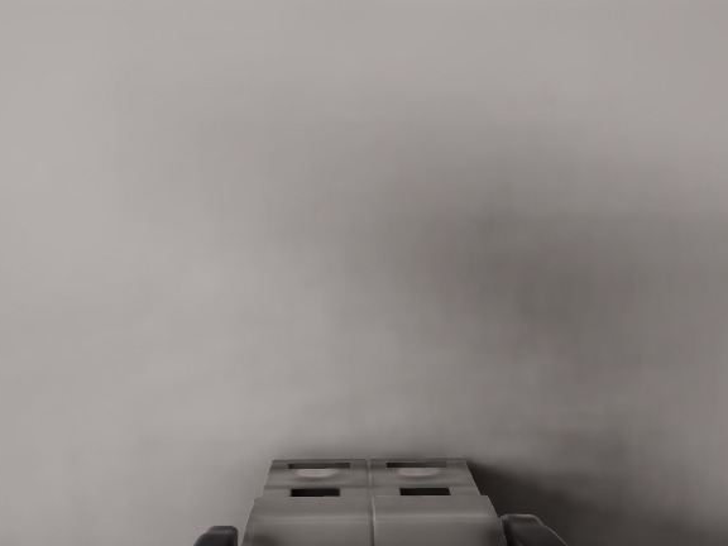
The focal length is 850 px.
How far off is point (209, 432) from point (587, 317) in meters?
0.070

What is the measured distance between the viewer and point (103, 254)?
0.149 metres

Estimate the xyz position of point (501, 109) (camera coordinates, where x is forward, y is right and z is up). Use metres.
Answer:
(0.148, 0.024, 0.028)

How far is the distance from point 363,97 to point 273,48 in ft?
0.058

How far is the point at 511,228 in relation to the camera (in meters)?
0.149

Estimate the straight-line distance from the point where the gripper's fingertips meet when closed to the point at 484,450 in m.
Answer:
0.038

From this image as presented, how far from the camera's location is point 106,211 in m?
0.148

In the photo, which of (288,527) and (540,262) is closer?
(288,527)

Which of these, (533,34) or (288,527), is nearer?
(288,527)

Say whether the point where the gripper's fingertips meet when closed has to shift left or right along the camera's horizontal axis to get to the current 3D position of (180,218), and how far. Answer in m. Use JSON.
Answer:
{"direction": "left", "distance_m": 0.033}

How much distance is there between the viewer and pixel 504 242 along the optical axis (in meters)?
0.149

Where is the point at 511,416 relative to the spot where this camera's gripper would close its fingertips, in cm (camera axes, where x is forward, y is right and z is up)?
(3.0, 2.5, 1.7)

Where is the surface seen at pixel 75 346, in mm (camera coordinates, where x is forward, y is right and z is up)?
(149, -51, -13)

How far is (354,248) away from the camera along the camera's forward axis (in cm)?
14.9

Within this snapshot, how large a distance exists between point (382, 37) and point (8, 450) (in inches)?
3.85

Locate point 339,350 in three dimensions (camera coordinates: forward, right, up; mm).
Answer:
(150, -4, -14)

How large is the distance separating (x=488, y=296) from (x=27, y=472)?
8.7 cm

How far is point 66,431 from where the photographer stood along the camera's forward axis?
150 mm

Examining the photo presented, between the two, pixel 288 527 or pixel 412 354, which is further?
pixel 412 354

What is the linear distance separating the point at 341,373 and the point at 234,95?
5.2 cm

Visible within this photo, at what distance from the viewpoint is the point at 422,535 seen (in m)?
0.110

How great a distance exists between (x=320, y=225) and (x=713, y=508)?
0.283ft

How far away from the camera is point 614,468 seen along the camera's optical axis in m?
0.152

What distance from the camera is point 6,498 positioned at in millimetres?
151
